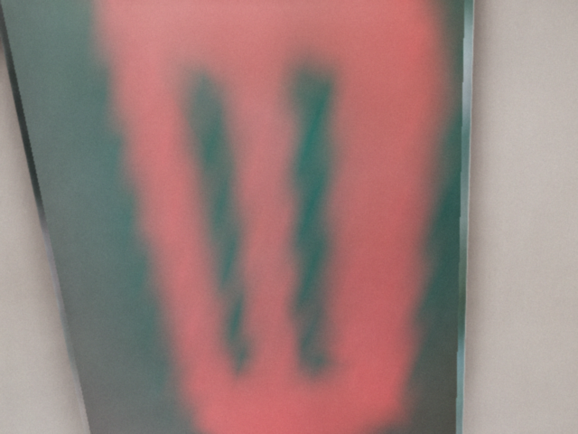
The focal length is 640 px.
What's the range from the camera to the surface at <166, 398> (centimeters)? Reply in plain English. Answer: Maybe 12.5 centimetres.
Give me the range from the camera to the surface at <241, 220>. (Unit: centimeters) Reply in plain English. Answer: 11.0 centimetres from the camera.
Does the surface at <173, 156> fall at a range of less than 20 centimetres from the camera? Yes or no? Answer: yes
How far off is the surface at <144, 289> from whoever took this picture (centimeters)? Reply in plain English. Answer: Roughly 11.5 centimetres.
Looking at this photo, what's the depth of the surface at <341, 145> (centimeters)? Reply in plain English. Answer: 10.5 centimetres from the camera.
If you measured from the camera, would the surface at <115, 392> or the surface at <100, 134> be closer? Reply in plain English. Answer: The closer one is the surface at <100, 134>.
